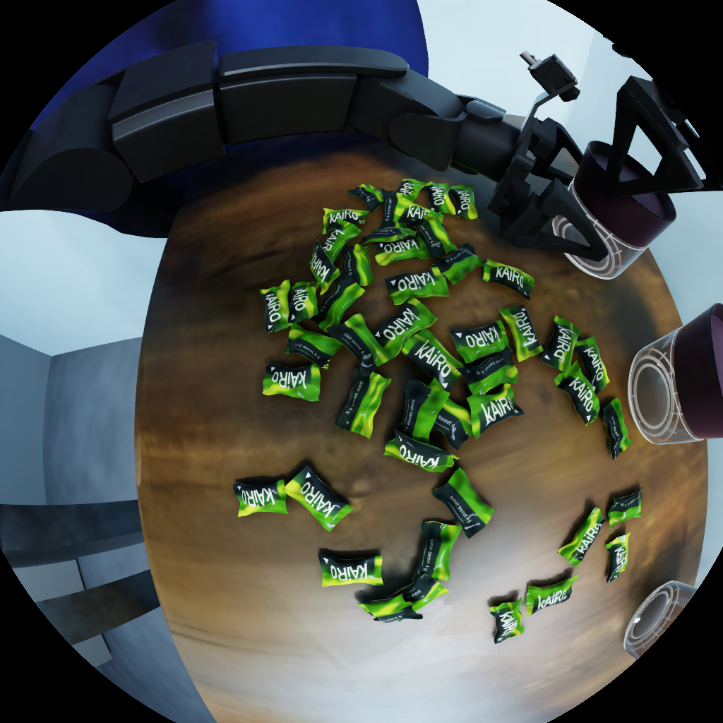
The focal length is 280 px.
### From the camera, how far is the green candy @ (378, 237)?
~20.8 centimeters.

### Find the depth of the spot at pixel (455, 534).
~15.2 centimeters.

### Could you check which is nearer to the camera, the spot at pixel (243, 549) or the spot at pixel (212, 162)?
The spot at pixel (243, 549).

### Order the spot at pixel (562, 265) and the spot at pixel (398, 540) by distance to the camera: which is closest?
The spot at pixel (398, 540).

